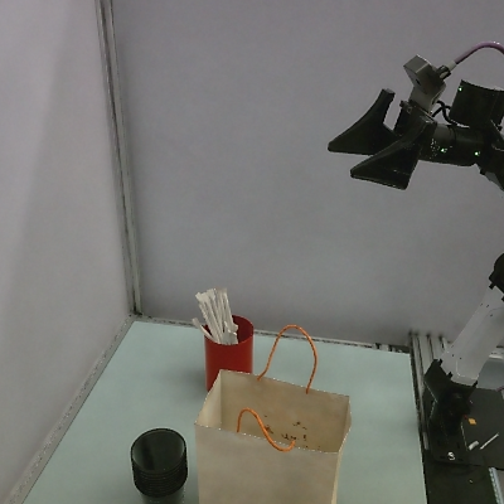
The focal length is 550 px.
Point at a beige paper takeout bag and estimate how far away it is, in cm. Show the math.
Location: (234, 461)
Edges: (199, 414), (351, 414)
Span in pixels = 351 - 199 = 152 px
Real span ≈ 23.5 cm
Distance = focal length × real span / span in pixels = 550 × 23.5 / 152 = 85.0 cm
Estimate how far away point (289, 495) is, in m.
0.801
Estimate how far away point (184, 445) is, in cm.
89.7
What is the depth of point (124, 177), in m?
1.307
